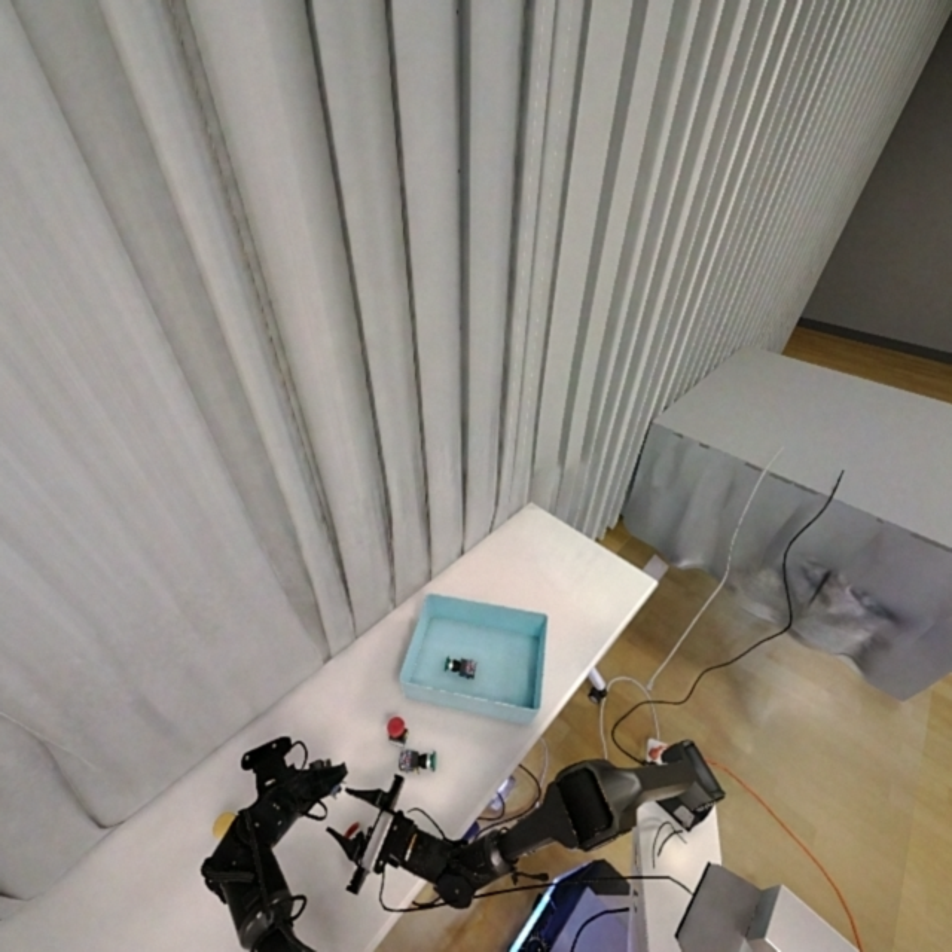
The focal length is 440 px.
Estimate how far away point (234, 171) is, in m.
0.48
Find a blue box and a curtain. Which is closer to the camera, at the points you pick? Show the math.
Blue box: pixel (493, 690), depth ~ 104.8 cm
Curtain: pixel (513, 49), depth ~ 67.6 cm
Depths: 67.6 < 104.8
Closer: curtain
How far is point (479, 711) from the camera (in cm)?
99.3
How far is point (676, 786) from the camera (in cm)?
69.3
